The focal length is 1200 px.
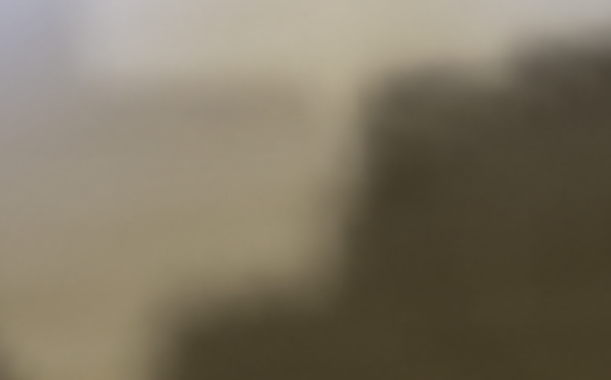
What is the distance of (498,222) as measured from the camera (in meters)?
0.16

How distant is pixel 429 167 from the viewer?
0.16m

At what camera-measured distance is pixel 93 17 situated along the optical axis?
150 mm

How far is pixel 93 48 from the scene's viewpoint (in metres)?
0.15

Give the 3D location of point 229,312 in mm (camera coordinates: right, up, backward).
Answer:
(-10, -16, -163)

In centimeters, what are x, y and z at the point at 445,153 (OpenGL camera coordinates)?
(1.8, 0.5, -15.6)

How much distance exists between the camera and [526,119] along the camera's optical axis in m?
0.15

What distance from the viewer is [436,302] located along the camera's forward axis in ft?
0.53

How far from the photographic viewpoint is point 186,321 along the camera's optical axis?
16.4 centimetres

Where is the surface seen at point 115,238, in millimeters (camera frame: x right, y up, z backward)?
(-25, -6, -160)

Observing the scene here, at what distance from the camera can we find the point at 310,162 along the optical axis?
6.16 inches

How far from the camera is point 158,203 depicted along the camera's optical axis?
0.16m

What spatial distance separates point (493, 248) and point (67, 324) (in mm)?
58

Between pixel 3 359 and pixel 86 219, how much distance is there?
0.02 meters
